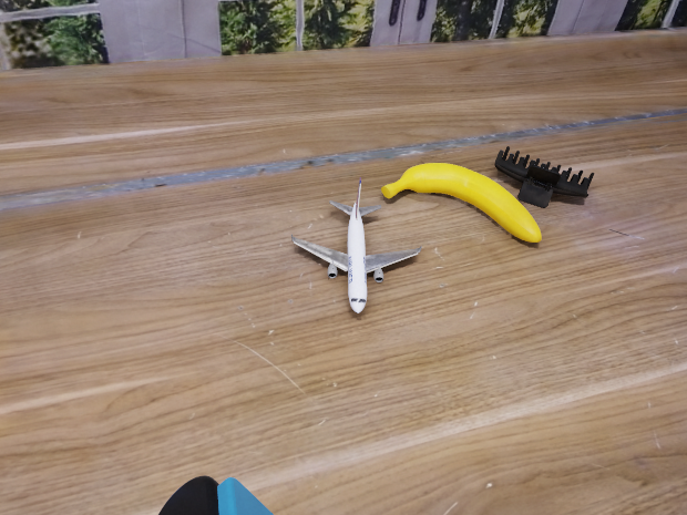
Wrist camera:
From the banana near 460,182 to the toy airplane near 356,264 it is 183 mm.
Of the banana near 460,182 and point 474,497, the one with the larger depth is the banana near 460,182.
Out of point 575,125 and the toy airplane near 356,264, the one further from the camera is point 575,125.
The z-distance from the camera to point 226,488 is 113 mm.
